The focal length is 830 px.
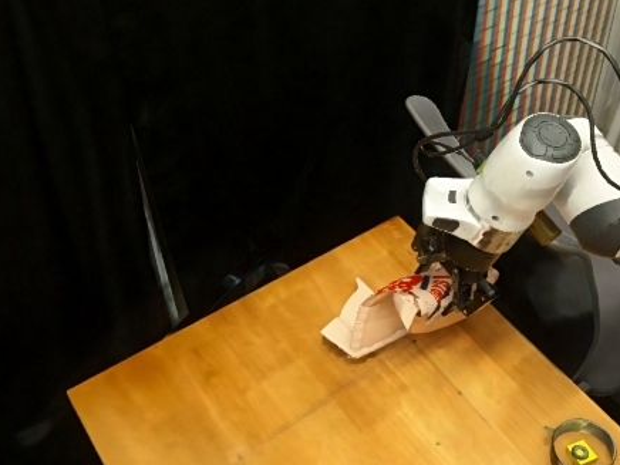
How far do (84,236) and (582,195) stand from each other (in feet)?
2.48

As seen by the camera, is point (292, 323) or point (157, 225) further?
point (157, 225)

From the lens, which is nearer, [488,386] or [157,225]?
[488,386]

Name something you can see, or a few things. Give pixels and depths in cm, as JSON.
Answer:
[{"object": "dark ring", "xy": [592, 427], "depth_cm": 112.9}, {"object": "pink shirt", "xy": [373, 322], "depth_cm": 120.9}]

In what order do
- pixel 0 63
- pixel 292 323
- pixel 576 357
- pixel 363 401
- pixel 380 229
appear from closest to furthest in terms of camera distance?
pixel 0 63 < pixel 363 401 < pixel 292 323 < pixel 380 229 < pixel 576 357

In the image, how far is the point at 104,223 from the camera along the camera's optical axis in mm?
1335

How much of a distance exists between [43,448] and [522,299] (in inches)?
35.54

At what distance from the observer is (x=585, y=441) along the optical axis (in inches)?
44.71

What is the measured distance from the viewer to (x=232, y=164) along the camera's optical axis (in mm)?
1483

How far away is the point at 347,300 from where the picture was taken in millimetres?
1291

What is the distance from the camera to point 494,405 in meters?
1.18

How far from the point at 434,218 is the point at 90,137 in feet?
1.77

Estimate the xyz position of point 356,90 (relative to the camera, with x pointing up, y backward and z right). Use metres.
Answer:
(0.275, -1.582, 0.089)

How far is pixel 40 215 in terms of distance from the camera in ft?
4.05

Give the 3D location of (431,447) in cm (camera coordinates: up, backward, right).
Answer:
(-29.1, -114.2, 16.6)

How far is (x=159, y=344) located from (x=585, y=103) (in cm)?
72.7

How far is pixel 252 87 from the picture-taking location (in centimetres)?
140.3

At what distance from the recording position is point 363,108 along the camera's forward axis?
5.347 ft
